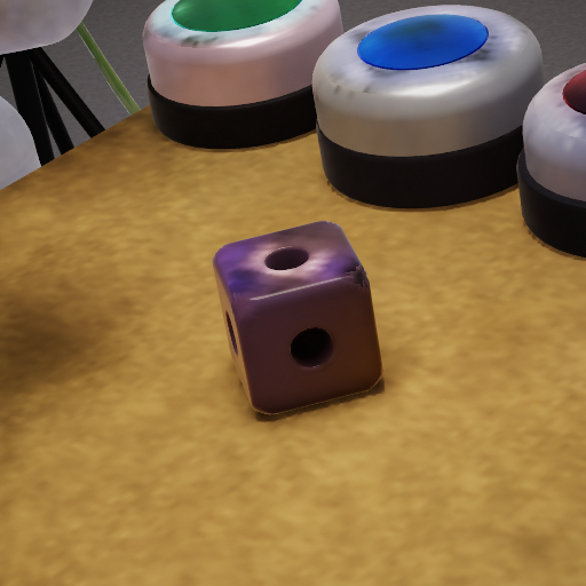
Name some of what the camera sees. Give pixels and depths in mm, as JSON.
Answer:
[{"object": "blue button", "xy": [467, 145], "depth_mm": 625}, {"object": "purple cube", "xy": [307, 326], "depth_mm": 537}]

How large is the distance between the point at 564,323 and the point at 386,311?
0.051 m

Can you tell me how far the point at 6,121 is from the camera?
1.164 metres

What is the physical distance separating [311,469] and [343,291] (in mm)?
46

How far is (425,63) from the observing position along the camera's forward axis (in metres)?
0.629

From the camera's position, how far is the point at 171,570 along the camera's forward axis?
0.498 metres

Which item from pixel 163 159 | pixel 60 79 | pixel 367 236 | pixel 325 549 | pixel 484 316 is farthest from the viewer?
pixel 60 79

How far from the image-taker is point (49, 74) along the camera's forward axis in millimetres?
2464

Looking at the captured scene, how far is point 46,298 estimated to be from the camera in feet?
2.047

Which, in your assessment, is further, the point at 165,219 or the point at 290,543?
the point at 165,219

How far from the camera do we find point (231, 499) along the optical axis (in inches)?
20.46

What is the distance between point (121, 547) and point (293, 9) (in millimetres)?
239

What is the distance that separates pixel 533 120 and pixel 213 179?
12.1 cm

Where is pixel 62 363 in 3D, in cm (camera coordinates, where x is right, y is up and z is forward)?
(-6.4, -1.9, 59.0)

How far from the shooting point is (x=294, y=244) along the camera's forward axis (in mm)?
553

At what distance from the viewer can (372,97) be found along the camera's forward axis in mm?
624

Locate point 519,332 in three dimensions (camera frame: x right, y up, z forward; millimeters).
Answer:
(60, -10, 566)

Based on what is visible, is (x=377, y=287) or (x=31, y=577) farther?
(x=377, y=287)
